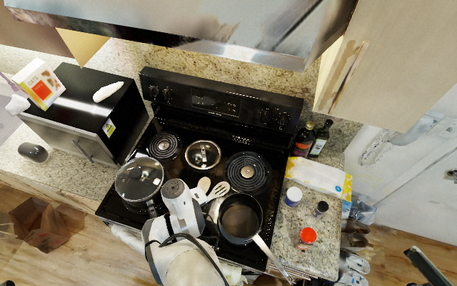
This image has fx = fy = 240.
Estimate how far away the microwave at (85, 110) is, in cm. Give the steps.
Real size ≈ 46.8 cm
Endpoints: (63, 150), (108, 72)
Apparent size = √((108 − 63)² + (150 − 72)²) = 90 px
Depth = focal length × real size ÷ apparent size = 240 × 46.8 ÷ 90 = 124.8 cm
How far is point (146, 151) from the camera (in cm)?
123.0
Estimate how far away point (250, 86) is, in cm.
108.1
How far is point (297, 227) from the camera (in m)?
1.063
